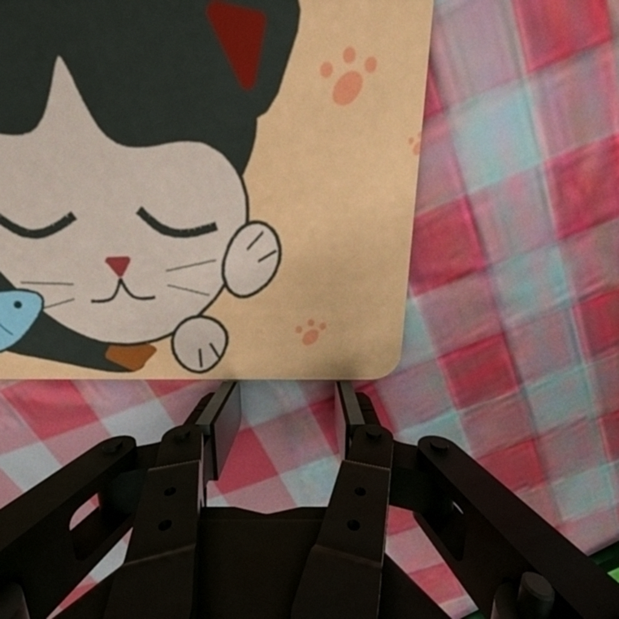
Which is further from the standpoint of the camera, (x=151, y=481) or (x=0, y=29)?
(x=0, y=29)

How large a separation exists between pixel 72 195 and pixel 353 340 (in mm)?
122

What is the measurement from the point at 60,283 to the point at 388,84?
0.145 m

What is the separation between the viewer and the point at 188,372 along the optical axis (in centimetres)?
14.0

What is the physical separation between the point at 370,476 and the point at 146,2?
0.156 meters

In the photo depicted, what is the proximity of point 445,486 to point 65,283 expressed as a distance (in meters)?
0.151

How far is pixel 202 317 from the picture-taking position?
133mm

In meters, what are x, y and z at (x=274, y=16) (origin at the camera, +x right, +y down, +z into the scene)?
(-0.012, -0.096, 0.105)

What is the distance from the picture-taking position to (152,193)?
0.392 ft

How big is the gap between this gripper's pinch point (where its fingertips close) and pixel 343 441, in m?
0.036

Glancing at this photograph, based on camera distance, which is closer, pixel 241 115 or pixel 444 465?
pixel 444 465

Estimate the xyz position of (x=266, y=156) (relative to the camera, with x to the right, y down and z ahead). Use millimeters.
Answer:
(-16, -55, 117)

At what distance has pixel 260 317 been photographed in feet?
0.439

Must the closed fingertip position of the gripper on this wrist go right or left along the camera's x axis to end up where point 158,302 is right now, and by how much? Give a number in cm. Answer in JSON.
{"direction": "left", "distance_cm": 5.2}

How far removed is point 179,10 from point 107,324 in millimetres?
115

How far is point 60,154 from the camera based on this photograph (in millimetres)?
115

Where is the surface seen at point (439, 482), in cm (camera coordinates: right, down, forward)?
(3.5, 4.6, 8.6)

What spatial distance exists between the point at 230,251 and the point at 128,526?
3.74 inches

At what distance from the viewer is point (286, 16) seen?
0.105 m

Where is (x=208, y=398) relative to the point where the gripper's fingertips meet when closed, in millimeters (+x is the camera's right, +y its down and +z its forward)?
(-33, -6, -7)

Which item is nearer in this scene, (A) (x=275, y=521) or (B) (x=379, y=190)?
(A) (x=275, y=521)

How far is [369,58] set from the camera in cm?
10.9

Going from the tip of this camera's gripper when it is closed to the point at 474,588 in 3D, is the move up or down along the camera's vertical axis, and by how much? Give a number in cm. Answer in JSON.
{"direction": "down", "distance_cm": 2.3}

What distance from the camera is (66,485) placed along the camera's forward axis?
80 millimetres

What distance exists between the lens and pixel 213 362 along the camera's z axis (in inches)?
5.48
